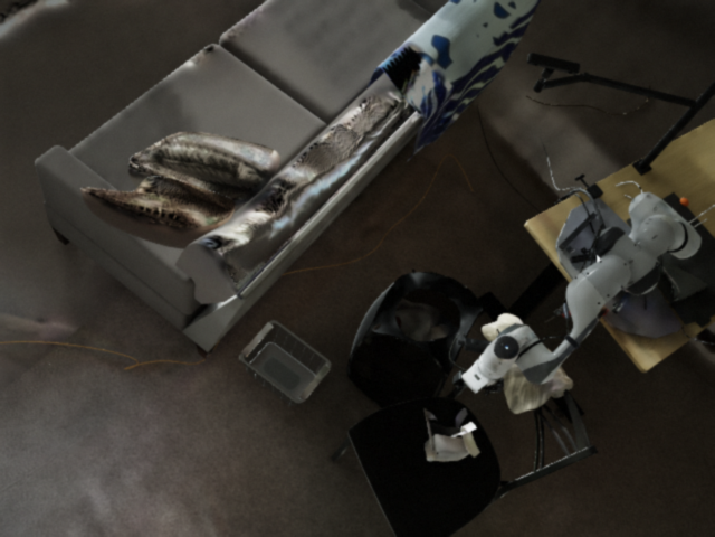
Q: Would a 0.7 meters slot accommodate the clear plastic bin @ (x=278, y=366) widthwise?
A: Yes
Q: Who is nearer to the camera, the black chair @ (x=393, y=450) or the sofa @ (x=227, y=132)?
A: black chair
